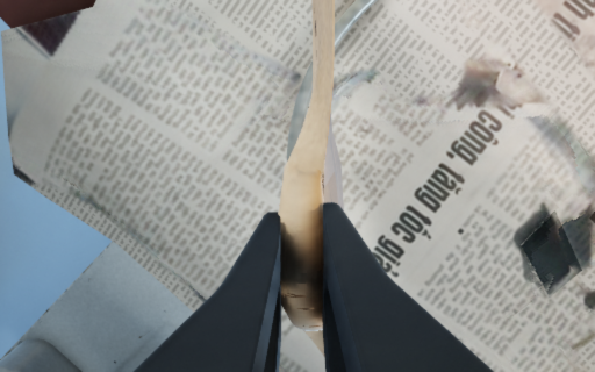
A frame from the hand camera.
Q: From where this photo was taken, how far away is pixel (521, 157)? Use meters. Roughly is fine.
A: About 0.30 meters.
Q: Quick one: depth of pixel (150, 200)? Use meters. Roughly is fine.
A: About 0.34 meters.
Q: Pixel (590, 121) is how far from the camera? Use meters. Roughly is fine.
A: About 0.30 meters.
Q: How far are pixel (150, 200) and pixel (239, 73) from each other? Use meters. Roughly is fine.
A: About 0.09 meters.
Q: How far into the scene is pixel (239, 73), counting from the camera? Use meters. Roughly is fine.
A: About 0.30 meters.
Q: What depth does the camera see pixel (295, 120) at? Use meters. Roughly is fine.
A: About 0.29 meters.
